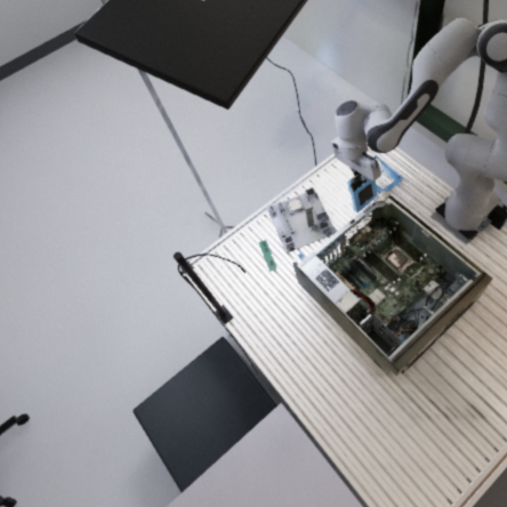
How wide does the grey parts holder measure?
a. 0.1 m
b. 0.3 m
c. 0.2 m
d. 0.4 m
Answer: c
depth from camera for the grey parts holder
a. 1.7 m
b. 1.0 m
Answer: a
